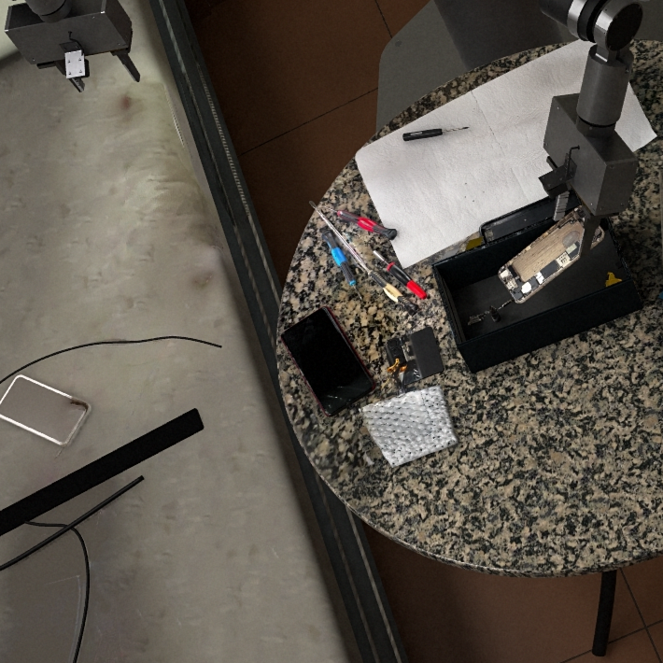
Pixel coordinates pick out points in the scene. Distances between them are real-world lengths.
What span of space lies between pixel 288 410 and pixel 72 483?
49.3 centimetres

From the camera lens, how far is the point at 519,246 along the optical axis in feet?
7.362

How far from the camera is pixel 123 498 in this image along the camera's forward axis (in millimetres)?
2592

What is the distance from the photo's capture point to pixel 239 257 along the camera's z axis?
2.929 m

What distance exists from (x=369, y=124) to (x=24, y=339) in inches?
38.42

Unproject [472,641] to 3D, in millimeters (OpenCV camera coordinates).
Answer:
(235, 519, 2858)

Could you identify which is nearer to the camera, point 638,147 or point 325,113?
point 638,147

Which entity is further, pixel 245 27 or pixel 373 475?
pixel 245 27

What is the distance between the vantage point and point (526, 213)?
7.596 feet

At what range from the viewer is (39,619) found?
100.00 inches

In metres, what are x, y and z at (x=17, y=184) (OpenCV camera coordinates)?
(-0.545, -0.255, 2.986)

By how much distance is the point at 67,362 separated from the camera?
2756 millimetres

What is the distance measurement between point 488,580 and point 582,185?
1.043m

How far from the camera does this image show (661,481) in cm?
206.4

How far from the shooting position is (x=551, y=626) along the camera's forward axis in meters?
2.823

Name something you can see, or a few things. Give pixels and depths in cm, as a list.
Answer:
- white-edged slab (18, 408): 273.4 cm
- red-edged phone (341, 385): 227.9 cm
- gold opened phone (544, 265): 215.1 cm

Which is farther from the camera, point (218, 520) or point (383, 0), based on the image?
point (383, 0)

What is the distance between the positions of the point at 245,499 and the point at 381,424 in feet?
1.221
